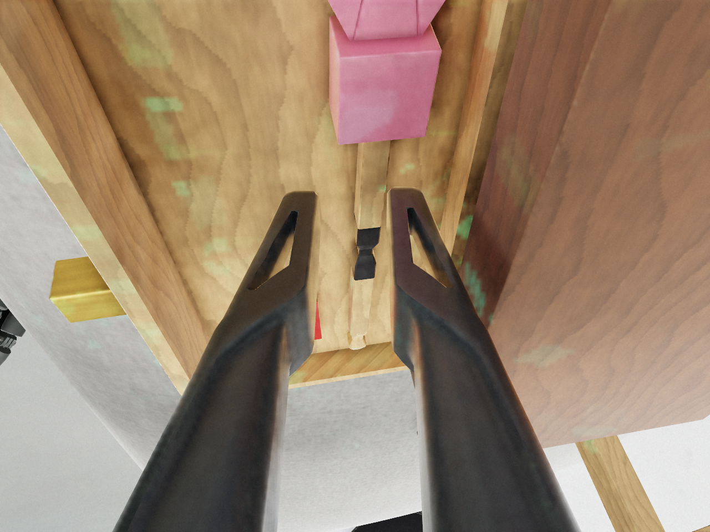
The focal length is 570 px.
For my depth test, please say which of pixel (283, 151) and pixel (324, 530) is the farther object.
Answer: pixel (324, 530)
What's the z-distance of pixel (88, 66) from the camera, in m? Roughly is fine.
Answer: 0.09 metres
How far does the camera sit from pixel (518, 358), in m? Roughly is fine.
Answer: 0.11 metres
